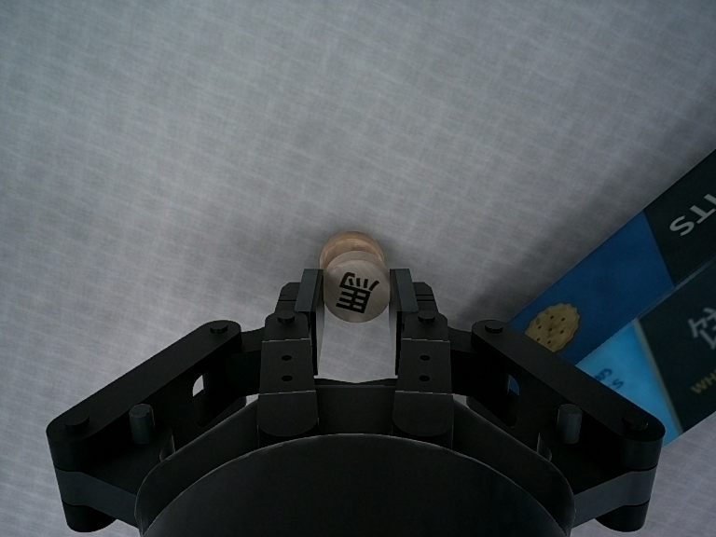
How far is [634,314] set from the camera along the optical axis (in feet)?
0.680

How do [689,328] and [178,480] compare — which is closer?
[178,480]

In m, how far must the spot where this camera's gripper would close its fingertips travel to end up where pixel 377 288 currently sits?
0.009

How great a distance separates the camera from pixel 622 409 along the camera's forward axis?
0.446 feet

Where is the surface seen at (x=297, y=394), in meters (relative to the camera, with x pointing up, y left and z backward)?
(-0.026, 0.012, -0.128)

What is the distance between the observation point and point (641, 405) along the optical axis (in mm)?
218

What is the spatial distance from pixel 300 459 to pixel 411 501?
16 millimetres

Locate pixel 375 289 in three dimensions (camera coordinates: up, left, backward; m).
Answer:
(-0.007, -0.006, -0.216)

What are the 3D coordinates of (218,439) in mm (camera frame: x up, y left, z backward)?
(-35, 29, -128)

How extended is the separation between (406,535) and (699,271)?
0.552ft

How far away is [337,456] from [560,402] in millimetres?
77

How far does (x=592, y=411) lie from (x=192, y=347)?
99 mm

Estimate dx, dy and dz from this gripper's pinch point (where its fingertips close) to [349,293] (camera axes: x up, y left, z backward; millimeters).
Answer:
(3, 3, -1)

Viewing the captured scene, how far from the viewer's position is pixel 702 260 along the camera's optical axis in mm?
200

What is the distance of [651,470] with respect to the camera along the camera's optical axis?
0.424 feet

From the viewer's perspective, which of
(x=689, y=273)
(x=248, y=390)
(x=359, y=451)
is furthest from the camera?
(x=689, y=273)

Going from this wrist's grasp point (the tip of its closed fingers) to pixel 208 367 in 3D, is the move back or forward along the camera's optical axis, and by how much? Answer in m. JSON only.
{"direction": "back", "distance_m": 0.056}

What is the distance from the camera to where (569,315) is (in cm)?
23.1

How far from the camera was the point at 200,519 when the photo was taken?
8.0 centimetres

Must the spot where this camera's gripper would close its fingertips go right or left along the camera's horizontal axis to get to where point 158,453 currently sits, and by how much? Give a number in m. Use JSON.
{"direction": "left", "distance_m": 0.042}

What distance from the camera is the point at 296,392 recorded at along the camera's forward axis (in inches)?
5.08

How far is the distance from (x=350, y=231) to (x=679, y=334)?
0.121 meters

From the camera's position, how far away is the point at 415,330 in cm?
17.0

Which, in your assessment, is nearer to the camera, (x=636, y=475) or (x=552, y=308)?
(x=636, y=475)

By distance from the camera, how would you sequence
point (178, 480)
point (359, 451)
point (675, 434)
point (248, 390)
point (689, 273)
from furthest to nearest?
point (675, 434), point (689, 273), point (248, 390), point (178, 480), point (359, 451)

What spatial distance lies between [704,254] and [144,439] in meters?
0.177

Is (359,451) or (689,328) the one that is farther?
(689,328)
